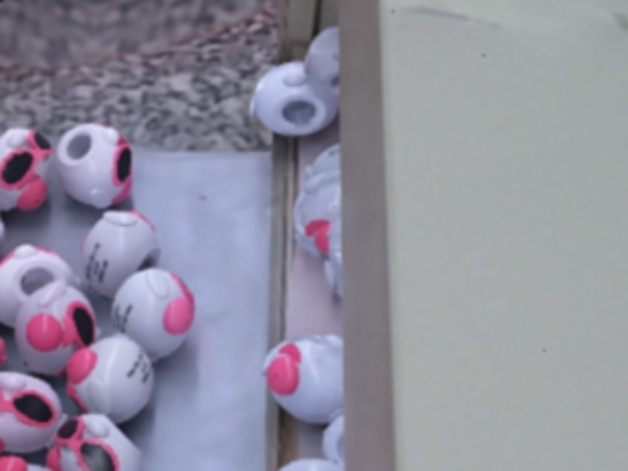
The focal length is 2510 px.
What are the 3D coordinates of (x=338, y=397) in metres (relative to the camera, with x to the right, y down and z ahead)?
(0.007, 0.043, 0.671)

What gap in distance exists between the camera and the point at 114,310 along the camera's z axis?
706 millimetres

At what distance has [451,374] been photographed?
313 mm

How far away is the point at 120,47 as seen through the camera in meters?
0.831

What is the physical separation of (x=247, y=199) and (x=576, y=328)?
17.84 inches

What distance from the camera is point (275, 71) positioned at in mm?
770

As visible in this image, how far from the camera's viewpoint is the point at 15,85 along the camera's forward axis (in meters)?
0.812

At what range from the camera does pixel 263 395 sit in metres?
0.708

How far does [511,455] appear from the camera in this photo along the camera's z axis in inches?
11.92

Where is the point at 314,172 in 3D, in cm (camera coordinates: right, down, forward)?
(0.0, -1.8, 74.4)

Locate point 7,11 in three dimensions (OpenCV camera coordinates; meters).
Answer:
(-0.103, -0.075, 0.843)

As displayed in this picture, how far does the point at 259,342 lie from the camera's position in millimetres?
724

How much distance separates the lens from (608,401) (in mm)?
311
